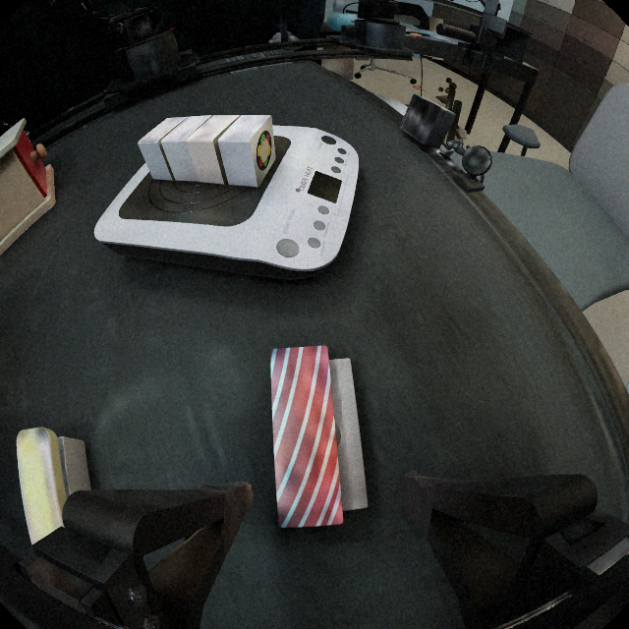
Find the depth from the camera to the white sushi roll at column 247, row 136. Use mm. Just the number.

148

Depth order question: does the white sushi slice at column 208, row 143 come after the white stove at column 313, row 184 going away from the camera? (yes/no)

No

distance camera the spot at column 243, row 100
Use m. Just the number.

0.337

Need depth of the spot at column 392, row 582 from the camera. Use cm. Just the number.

10.4

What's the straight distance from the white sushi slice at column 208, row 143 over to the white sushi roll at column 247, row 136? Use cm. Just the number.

2.5

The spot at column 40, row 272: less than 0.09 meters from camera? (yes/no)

No

